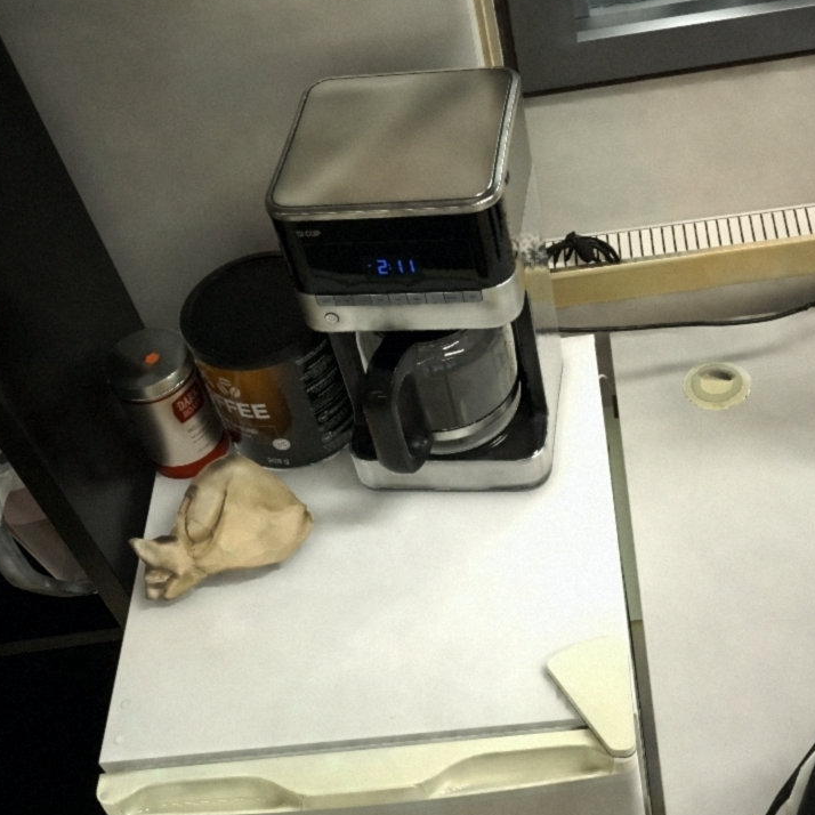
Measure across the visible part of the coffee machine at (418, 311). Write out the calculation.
Real size ≈ 40.7 cm
Edge pixels: (381, 73), (446, 491)
Size in pixels = sqrt((446 - 381)^2 + (491 - 73)^2) = 423 px
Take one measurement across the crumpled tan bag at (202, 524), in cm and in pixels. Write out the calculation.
Real size ≈ 16.3 cm
Edge pixels: (133, 549), (294, 493)
Size in pixels = sqrt((294 - 133)^2 + (549 - 493)^2) = 170 px
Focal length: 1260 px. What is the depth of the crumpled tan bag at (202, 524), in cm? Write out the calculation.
Depth = focal length * real size / size in pixels = 1260 * 16.3 / 170 = 120.8 cm
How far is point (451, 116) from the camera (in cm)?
107.9
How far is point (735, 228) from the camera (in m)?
1.457
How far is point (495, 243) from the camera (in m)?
1.031
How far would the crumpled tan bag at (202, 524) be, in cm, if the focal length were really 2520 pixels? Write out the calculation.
Depth = focal length * real size / size in pixels = 2520 * 16.3 / 170 = 241.6 cm
